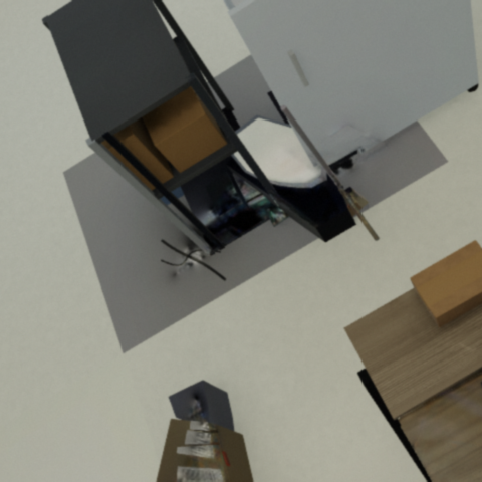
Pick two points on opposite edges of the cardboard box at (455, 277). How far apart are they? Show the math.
True span: about 11.2 cm
Edges: (444, 258), (473, 308)
Apparent span = sqrt((473 - 444)^2 + (308 - 258)^2) = 58 px
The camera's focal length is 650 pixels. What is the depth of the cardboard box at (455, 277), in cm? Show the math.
Depth = focal length * true span / apparent span = 650 * 11.2 / 58 = 125.5 cm
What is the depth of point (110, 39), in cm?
182.3
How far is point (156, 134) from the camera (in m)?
1.841
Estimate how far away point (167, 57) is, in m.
1.720
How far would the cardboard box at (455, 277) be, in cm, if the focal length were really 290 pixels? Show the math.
Depth = focal length * true span / apparent span = 290 * 11.2 / 58 = 56.0 cm
